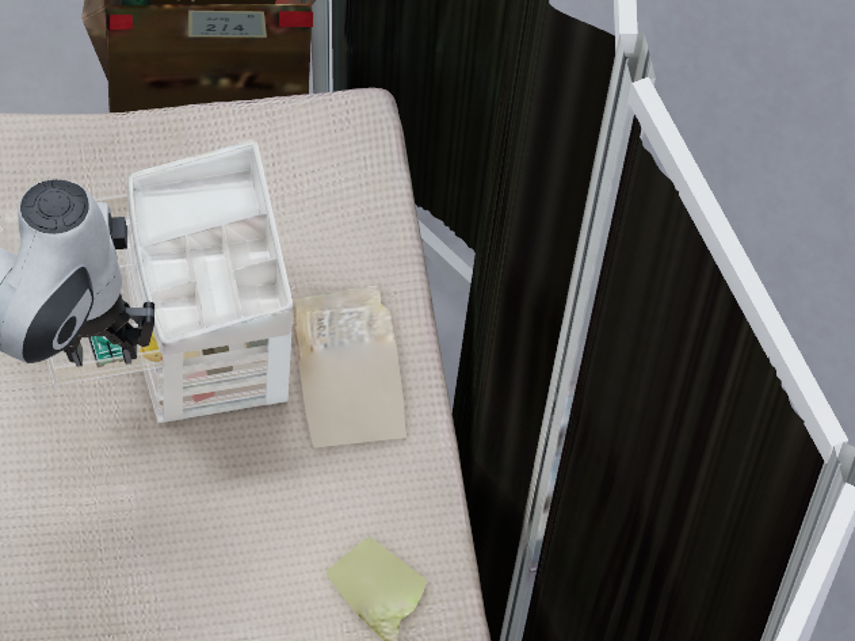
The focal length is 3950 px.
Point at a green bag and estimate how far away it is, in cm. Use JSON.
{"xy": [382, 575], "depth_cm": 440.9}
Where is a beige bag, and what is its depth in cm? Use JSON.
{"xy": [340, 403], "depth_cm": 448.4}
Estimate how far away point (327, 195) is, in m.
4.625
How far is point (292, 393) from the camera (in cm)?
451.5
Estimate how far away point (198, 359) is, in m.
4.391
